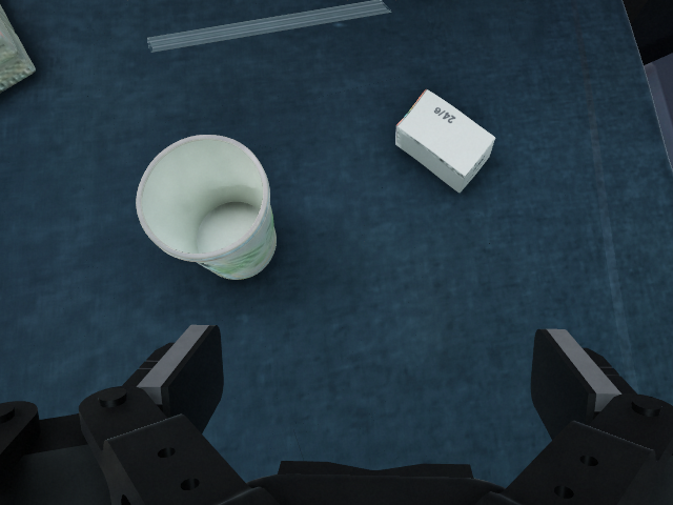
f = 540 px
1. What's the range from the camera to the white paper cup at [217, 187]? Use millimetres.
353
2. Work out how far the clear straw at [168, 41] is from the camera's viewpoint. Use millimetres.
409
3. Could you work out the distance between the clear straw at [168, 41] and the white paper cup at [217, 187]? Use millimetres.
137
